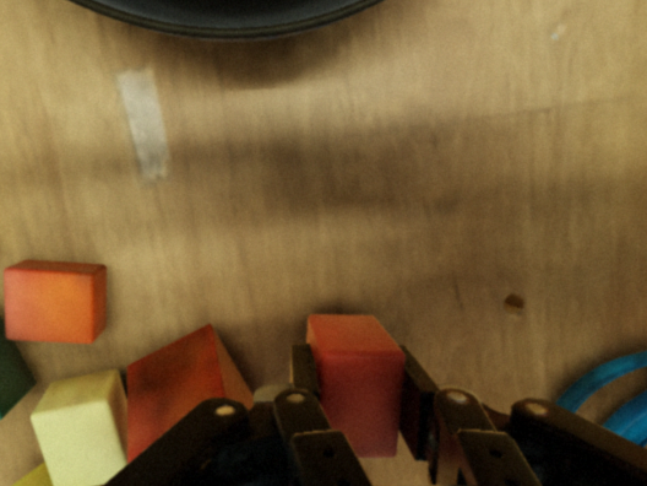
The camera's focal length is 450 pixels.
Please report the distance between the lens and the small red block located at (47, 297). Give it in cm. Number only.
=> 16.0
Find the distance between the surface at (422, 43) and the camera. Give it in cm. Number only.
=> 17.8
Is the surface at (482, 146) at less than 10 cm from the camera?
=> No
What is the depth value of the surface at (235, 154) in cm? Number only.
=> 17.6
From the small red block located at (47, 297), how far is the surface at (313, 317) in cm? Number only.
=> 9.9
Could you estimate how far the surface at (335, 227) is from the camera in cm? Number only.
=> 18.7
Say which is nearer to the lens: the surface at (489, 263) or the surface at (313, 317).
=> surface at (313, 317)
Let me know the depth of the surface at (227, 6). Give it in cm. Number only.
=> 15.2
